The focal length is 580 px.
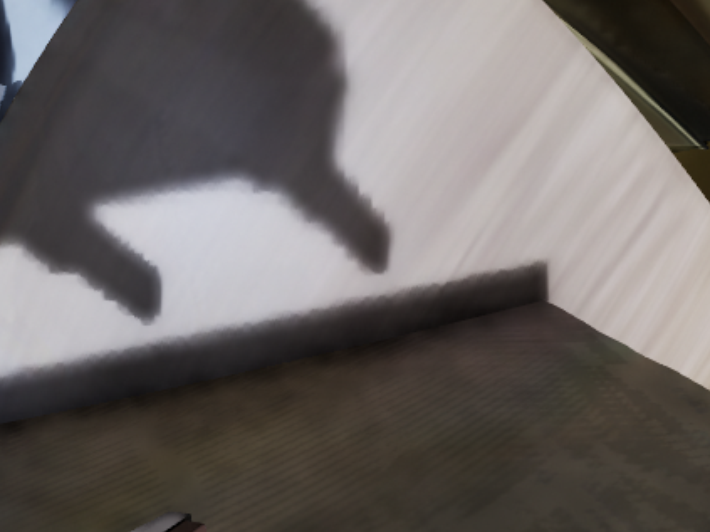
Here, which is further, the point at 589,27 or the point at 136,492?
the point at 589,27

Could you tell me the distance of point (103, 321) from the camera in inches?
6.48

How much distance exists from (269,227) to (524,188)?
91 millimetres

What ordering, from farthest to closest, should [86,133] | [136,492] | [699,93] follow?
[699,93] → [86,133] → [136,492]

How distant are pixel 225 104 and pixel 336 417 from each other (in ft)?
0.304

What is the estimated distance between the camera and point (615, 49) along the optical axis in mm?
498

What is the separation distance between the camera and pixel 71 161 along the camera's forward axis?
15.0 centimetres

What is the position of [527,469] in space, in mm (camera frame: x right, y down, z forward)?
(38, 46, 121)

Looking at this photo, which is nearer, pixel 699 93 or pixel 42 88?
pixel 42 88

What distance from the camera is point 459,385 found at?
0.528 ft

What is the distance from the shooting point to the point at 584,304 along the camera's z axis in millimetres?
224

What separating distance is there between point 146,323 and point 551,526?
0.127m

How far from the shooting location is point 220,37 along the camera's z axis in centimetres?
15.4

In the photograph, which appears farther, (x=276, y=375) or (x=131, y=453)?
(x=276, y=375)

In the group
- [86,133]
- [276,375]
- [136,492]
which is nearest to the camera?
[136,492]

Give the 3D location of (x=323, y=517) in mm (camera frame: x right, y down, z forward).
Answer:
(-8, 53, 114)

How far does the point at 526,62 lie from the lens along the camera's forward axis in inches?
7.31

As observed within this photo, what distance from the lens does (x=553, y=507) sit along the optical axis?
107 mm

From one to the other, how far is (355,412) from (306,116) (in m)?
0.086

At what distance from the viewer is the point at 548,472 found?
0.389 feet

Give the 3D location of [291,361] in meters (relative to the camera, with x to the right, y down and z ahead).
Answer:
(-0.021, 0.031, 0.186)

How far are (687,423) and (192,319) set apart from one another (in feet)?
0.474

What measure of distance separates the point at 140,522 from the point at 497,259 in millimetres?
147
